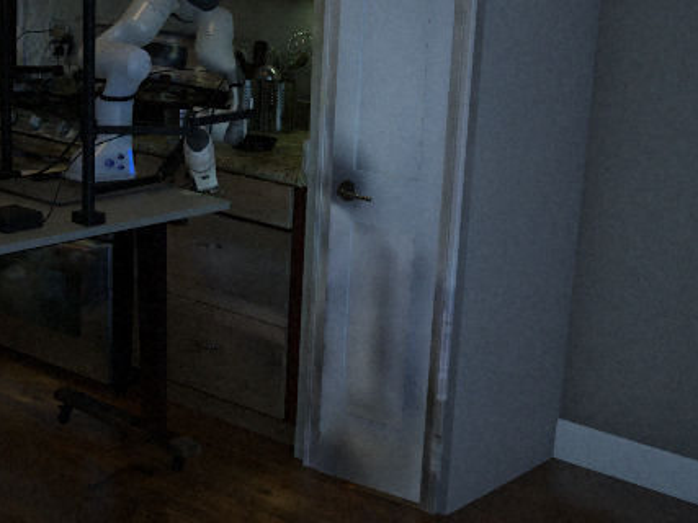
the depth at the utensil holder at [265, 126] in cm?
463 centimeters.
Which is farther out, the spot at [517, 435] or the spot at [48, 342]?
The spot at [48, 342].
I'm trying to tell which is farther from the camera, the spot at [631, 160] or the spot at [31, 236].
The spot at [631, 160].
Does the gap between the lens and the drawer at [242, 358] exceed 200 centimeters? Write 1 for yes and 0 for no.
1
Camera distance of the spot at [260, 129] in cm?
466 centimeters.
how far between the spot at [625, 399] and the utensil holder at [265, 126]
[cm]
153 centimeters.
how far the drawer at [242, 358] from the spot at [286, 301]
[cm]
29 centimeters.
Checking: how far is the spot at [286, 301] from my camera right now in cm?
409 centimeters.
